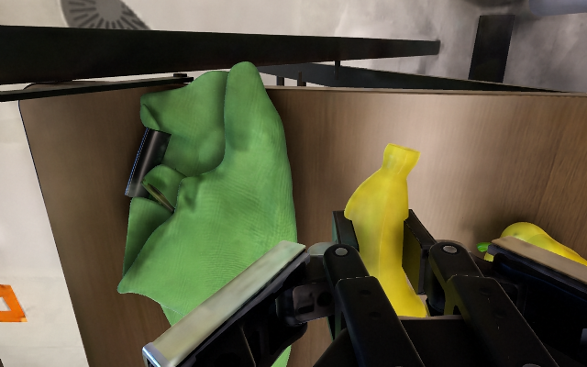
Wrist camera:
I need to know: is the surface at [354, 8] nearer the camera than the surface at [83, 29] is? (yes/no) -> no
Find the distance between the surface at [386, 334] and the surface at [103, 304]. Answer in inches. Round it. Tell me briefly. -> Close to 11 inches.
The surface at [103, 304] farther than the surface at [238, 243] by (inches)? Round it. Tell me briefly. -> 2 inches farther.
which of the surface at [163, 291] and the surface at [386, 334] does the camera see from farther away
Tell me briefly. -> The surface at [163, 291] is deeper.
